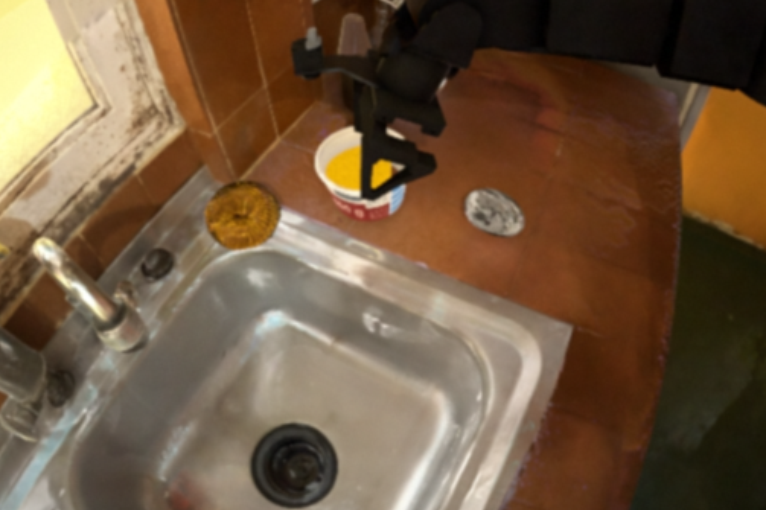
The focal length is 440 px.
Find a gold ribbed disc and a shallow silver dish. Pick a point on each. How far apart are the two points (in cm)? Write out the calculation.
Gold ribbed disc: at (241, 224), depth: about 50.9 cm
Shallow silver dish: at (501, 209), depth: about 52.3 cm
Offset across the image: about 31.5 cm
Depth offset = 52.3 - 50.9 = 1.4 cm
Total distance = sqrt(offset across the image^2 + depth offset^2) = sqrt(31.5^2 + 1.4^2) = 31.5 cm
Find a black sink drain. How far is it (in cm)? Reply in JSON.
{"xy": [285, 466], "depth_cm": 53.5}
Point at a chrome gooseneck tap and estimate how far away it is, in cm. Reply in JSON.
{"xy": [116, 320], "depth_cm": 25.2}
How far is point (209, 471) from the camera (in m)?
0.484
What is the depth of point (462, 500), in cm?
33.9
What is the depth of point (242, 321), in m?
0.602
